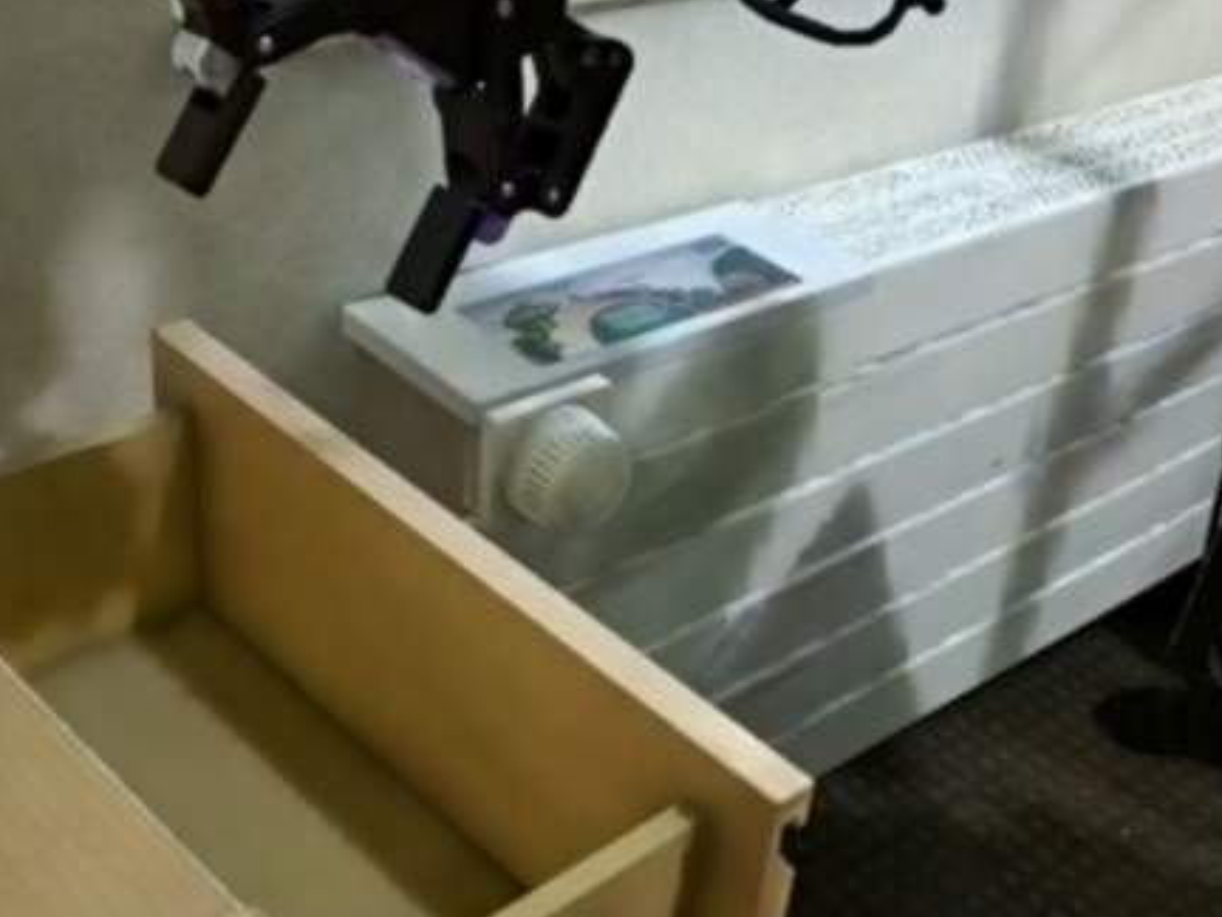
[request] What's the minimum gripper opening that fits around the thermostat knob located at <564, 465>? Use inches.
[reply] Approximately 2.4 inches
